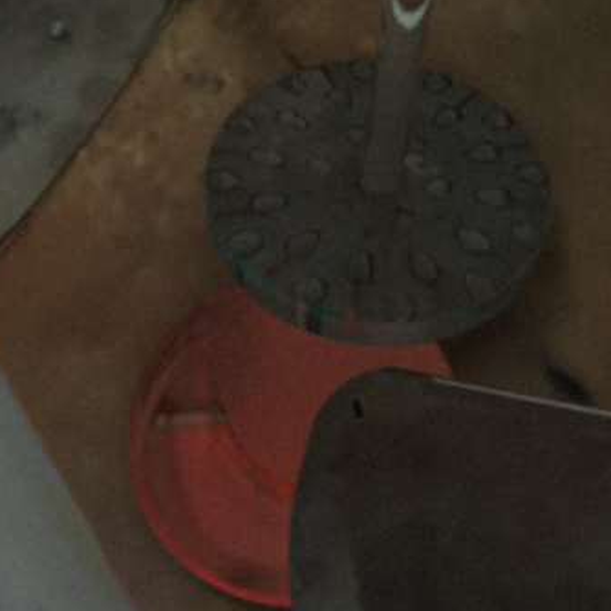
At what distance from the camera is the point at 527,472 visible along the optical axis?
19.0 centimetres

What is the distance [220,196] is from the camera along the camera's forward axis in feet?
1.151

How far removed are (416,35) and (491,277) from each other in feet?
0.297

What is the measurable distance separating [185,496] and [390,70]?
0.168 metres

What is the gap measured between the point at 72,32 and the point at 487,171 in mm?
201

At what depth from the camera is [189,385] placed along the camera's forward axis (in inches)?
14.21

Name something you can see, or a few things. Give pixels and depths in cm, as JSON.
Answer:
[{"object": "grey perforated disc", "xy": [390, 200], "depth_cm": 35.3}]

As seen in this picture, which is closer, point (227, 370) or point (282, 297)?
point (282, 297)

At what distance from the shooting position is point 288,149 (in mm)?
366

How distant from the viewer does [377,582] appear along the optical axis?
7.85 inches

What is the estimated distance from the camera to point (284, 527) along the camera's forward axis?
340mm

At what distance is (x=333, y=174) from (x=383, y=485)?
185mm

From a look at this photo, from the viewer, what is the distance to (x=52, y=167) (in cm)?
40.0

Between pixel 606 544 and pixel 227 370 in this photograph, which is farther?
pixel 227 370

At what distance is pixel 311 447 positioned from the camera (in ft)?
0.644

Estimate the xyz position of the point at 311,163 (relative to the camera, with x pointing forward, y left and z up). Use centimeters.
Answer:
(36.4, -0.2, 5.5)

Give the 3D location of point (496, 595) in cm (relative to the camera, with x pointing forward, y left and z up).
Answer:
(19.7, -3.9, -6.0)
